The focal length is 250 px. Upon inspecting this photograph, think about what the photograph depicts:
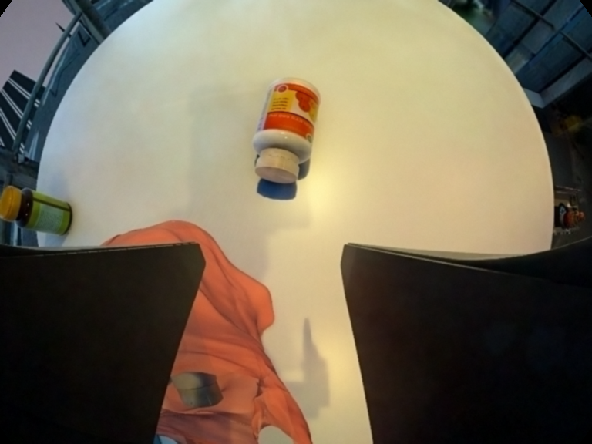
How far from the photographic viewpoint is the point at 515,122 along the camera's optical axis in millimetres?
270

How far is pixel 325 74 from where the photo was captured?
0.275 meters

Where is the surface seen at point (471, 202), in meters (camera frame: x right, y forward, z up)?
(0.211, 0.246, 0.024)

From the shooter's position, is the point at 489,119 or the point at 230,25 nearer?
the point at 489,119

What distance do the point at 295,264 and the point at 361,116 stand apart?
7.16 inches

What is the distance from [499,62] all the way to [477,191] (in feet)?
1.070

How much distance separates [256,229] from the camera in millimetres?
241

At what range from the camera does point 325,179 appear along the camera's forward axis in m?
0.250

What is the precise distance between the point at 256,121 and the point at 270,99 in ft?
0.183

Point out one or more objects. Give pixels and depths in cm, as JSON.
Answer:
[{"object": "yellow capped bottle", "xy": [45, 217], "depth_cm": 19.3}]

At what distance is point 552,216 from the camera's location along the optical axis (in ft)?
0.797

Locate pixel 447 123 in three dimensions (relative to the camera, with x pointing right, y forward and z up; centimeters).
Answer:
(19.7, 26.4, 12.8)

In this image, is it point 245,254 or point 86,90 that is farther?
point 86,90

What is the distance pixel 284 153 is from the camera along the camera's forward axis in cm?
20.7

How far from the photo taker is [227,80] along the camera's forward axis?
274mm

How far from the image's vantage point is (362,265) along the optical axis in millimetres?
62

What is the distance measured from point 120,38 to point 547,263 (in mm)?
598

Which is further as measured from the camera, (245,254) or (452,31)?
(452,31)
